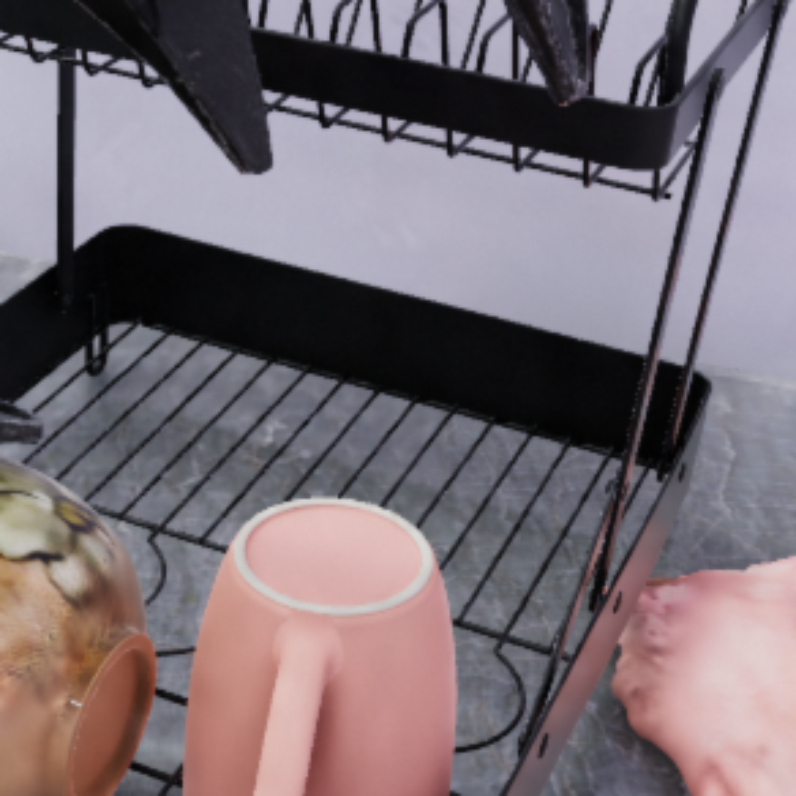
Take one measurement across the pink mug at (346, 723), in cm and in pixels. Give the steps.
Real span ≈ 7.8 cm
Endpoints: (186, 723), (454, 723)
Span in pixels = 454 - 186 = 268 px
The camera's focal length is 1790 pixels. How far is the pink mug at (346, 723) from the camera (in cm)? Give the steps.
Depth = focal length * real span / span in pixels = 1790 * 7.8 / 268 = 52.1 cm
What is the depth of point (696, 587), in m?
0.694
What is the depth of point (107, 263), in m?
0.829
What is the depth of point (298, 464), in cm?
79.1
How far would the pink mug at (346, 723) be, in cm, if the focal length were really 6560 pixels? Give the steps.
Depth = focal length * real span / span in pixels = 6560 * 7.8 / 268 = 190.9 cm
